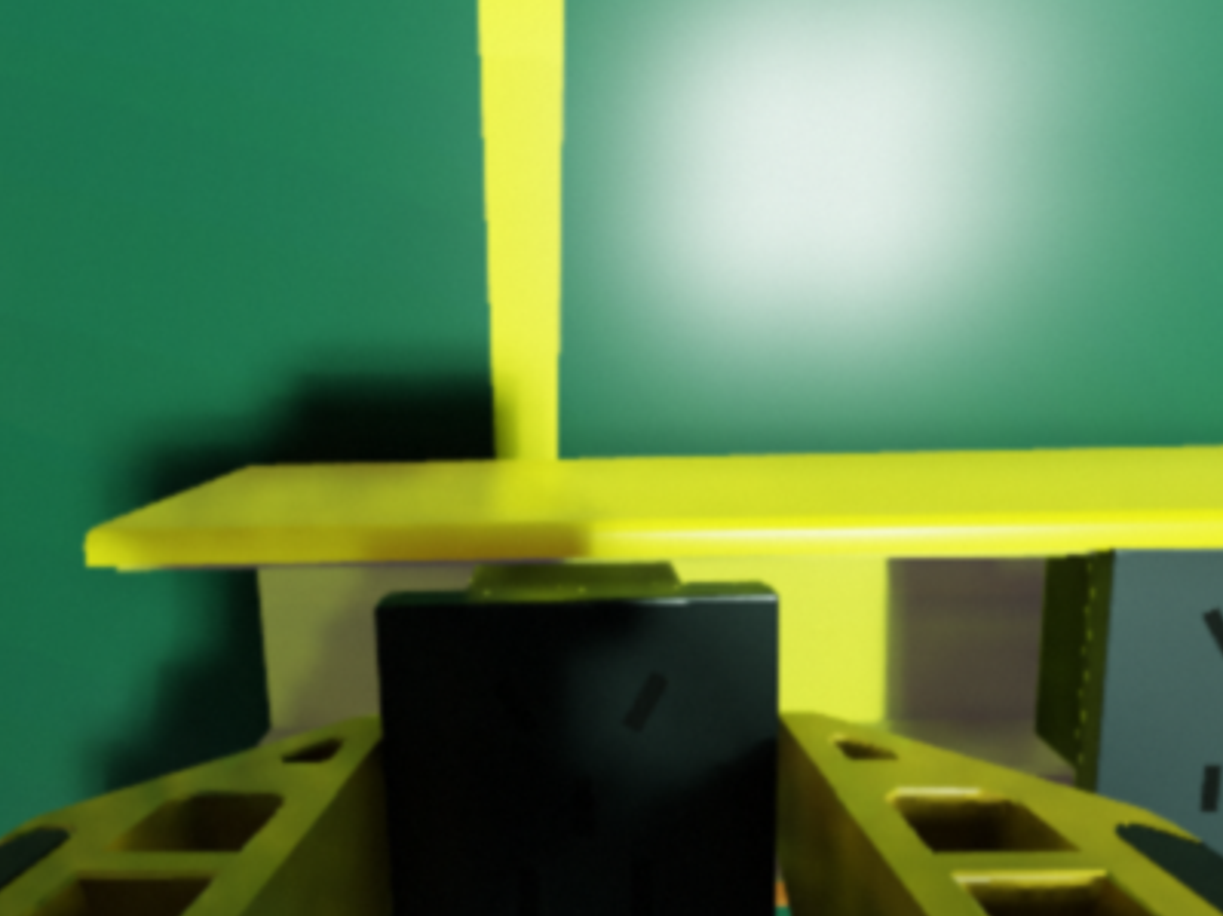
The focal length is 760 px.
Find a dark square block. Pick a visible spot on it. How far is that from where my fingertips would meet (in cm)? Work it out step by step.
Where the fingertips would meet: pixel (583, 748), depth ≈ 9.2 cm
Dark square block: pixel (642, 853), depth ≈ 8.4 cm
Ahead = object depth - fingertip depth = 8.4 - 9.2 = -0.8 cm
Right of the fingertips ≈ 0.6 cm
Down from the fingertips ≈ 0.8 cm
Total distance = sqrt(ahead^2 + right^2 + down^2) = sqrt((-0.8)^2 + 0.6^2 + 0.8^2) = 1.3 cm
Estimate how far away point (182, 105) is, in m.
0.138
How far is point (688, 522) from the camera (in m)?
0.097
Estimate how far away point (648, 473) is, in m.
0.128
